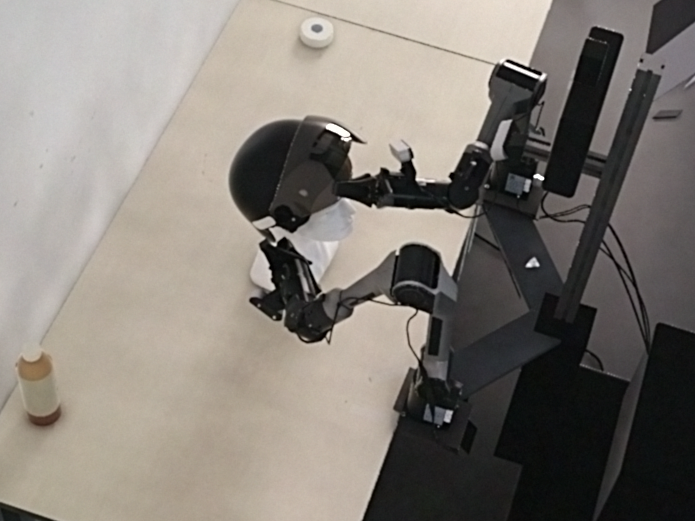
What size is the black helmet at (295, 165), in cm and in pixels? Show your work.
True size ≈ 24.9 cm
Opposite edges: (244, 217), (340, 122)
Size in pixels = √((340 - 244)² + (217 - 122)²) = 135 px
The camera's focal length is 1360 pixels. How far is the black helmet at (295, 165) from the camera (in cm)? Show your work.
Depth = focal length × true size / size in pixels = 1360 × 24.9 / 135 = 250.8 cm
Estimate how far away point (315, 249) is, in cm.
265.8
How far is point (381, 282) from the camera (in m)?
2.22
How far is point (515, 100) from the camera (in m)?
2.48
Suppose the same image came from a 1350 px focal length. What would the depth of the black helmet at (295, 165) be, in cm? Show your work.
Depth = focal length × true size / size in pixels = 1350 × 24.9 / 135 = 249.0 cm
